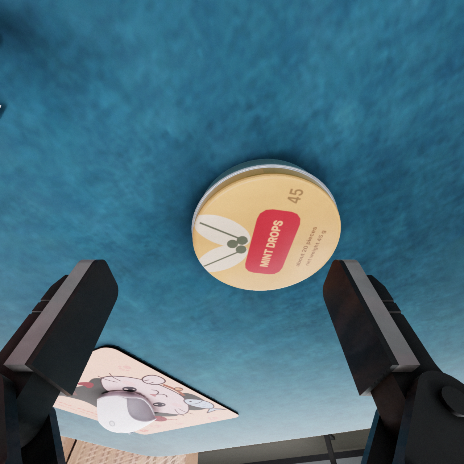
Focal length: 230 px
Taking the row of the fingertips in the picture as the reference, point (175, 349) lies below it.
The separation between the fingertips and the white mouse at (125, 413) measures 0.30 m.
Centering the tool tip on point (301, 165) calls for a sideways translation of 0.04 m right.
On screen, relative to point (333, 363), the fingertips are higher.
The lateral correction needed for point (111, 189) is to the left.
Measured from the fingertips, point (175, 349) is 0.18 m away.
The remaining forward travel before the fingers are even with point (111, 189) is 0.05 m.
